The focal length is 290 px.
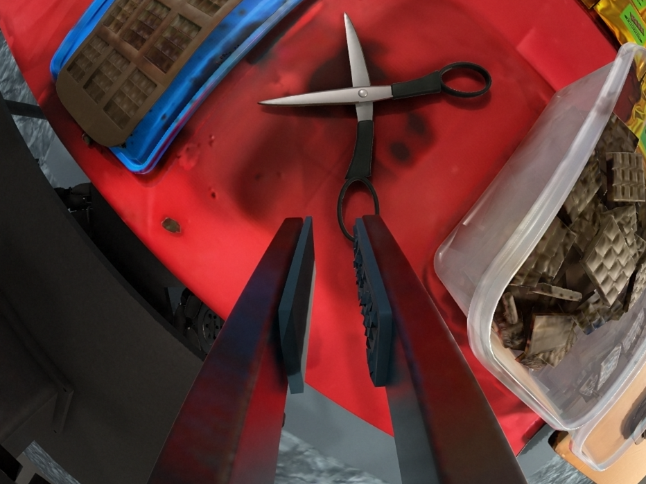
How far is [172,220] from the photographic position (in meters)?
0.167

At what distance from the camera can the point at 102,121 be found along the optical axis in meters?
0.145

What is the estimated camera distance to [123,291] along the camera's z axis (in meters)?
0.215

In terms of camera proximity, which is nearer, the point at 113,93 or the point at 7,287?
the point at 113,93

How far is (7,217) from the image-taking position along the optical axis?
0.680 feet

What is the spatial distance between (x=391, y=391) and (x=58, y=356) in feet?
1.317

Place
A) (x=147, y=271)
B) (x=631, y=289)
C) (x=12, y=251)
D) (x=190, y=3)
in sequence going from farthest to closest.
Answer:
(x=147, y=271), (x=12, y=251), (x=190, y=3), (x=631, y=289)

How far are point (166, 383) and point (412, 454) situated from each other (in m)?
0.282

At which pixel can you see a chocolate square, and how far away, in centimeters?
(554, 330), 12.7 centimeters

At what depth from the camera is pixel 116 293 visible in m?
0.216

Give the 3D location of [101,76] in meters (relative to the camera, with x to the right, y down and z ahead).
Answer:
(-0.160, -0.117, 0.145)

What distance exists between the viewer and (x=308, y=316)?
69 millimetres

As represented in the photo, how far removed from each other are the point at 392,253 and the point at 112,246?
45.2cm

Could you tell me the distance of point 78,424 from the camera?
26.0 cm

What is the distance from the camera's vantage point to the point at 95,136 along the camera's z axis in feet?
0.479

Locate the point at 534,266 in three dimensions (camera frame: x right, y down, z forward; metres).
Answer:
(0.093, 0.011, 0.107)

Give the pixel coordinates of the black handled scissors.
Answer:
(359, 169)

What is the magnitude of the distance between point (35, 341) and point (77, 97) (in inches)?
12.35

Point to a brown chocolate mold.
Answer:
(145, 14)

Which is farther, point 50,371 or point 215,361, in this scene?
point 50,371
